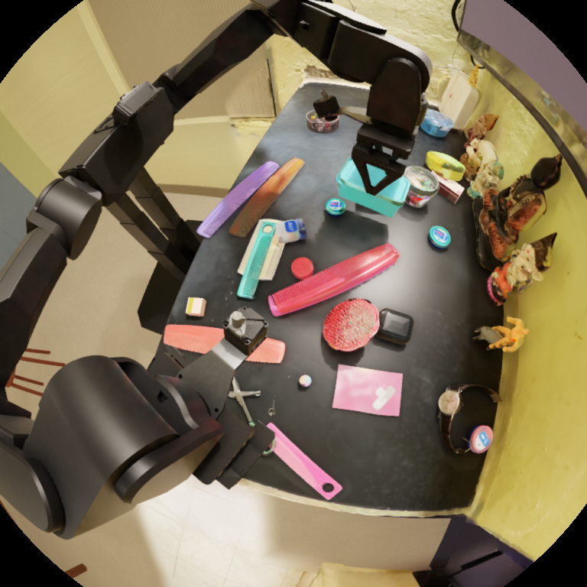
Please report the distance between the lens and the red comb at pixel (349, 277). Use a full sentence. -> The camera's distance to the red comb at pixel (349, 277) comes out to 37.4cm.
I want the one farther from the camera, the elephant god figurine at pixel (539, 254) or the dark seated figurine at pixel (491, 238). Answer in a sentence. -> Out of the elephant god figurine at pixel (539, 254) and the dark seated figurine at pixel (491, 238), the one further from the camera is the dark seated figurine.
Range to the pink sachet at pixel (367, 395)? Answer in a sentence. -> Seen from the camera, the pink sachet at pixel (367, 395) lies at a depth of 31.6cm.
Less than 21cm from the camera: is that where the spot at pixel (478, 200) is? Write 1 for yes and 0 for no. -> 0
